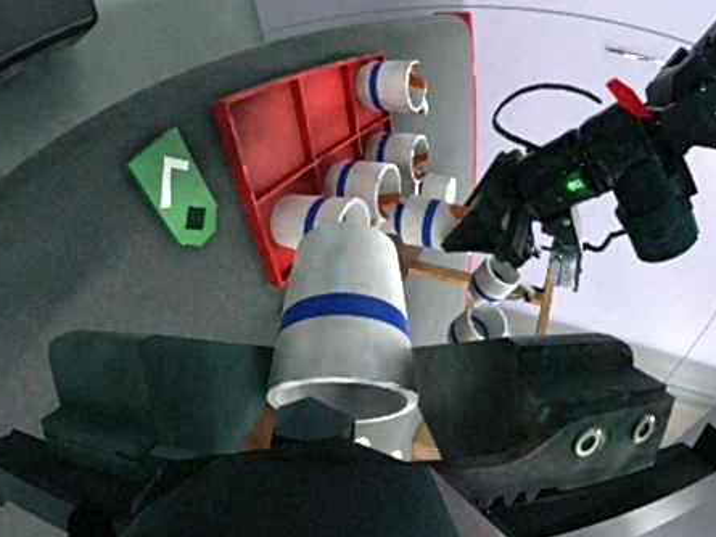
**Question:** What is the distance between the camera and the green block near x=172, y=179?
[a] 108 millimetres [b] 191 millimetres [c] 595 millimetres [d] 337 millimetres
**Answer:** [b]

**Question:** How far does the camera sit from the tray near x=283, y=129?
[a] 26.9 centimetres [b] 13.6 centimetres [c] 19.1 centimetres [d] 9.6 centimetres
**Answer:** [a]

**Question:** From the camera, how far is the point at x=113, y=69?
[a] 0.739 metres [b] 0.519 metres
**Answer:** [a]

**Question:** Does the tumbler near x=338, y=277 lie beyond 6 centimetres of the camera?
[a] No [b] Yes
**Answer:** [b]

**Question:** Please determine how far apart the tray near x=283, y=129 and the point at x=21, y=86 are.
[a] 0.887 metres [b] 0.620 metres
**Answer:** [a]

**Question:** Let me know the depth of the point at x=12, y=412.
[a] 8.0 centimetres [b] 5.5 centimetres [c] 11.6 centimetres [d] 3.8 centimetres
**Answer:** [c]

